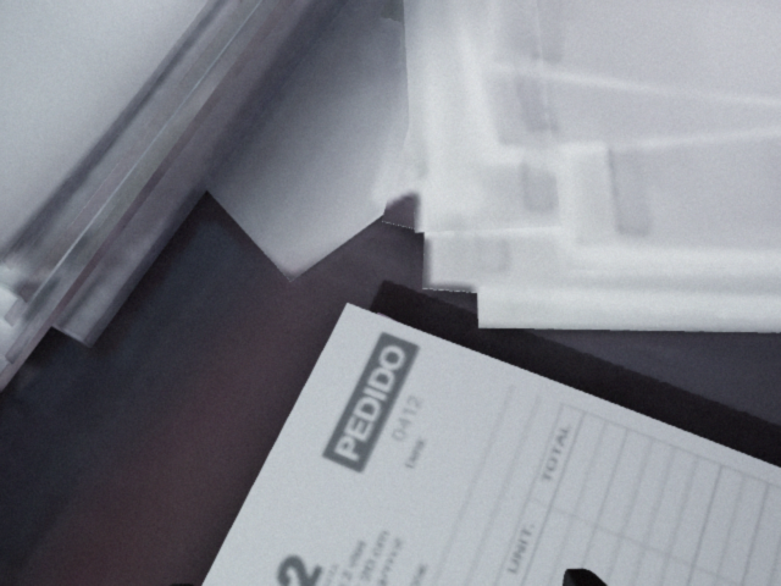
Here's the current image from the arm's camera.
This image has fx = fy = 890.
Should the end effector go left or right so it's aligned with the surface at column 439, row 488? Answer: Right
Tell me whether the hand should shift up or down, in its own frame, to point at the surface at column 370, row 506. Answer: Down
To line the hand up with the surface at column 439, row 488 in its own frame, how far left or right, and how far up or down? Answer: 1.3 cm to the right; 4.7 cm down
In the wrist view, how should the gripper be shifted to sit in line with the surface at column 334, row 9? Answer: 1.6 cm to the left; 4.8 cm up
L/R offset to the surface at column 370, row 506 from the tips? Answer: 0.3 cm to the left
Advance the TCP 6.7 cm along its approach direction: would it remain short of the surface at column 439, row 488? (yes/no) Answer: Yes
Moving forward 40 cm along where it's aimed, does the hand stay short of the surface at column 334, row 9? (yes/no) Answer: No
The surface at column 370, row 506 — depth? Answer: 20.9 cm
